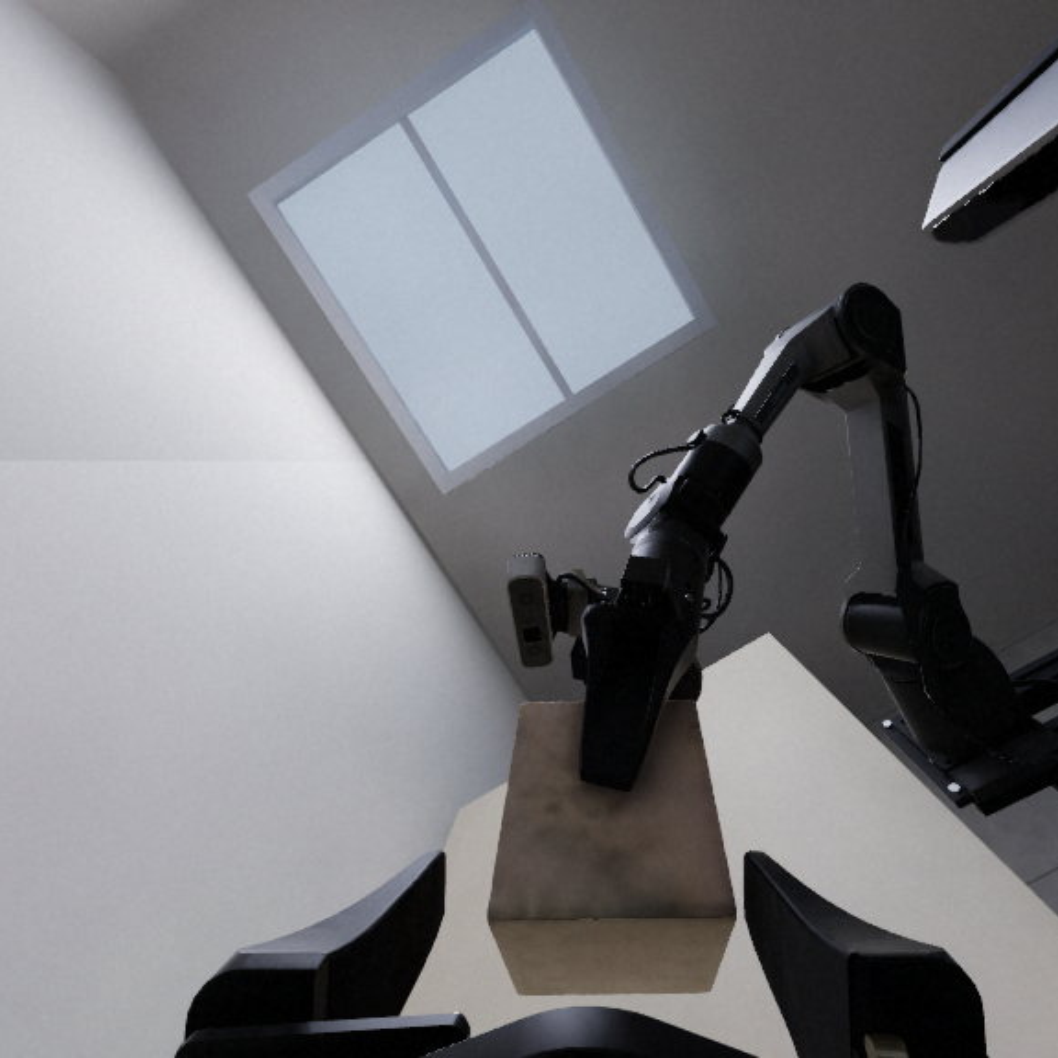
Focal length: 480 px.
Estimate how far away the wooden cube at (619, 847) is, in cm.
16.4
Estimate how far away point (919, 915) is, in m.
0.38
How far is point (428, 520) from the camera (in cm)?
152.5
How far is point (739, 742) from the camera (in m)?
0.68
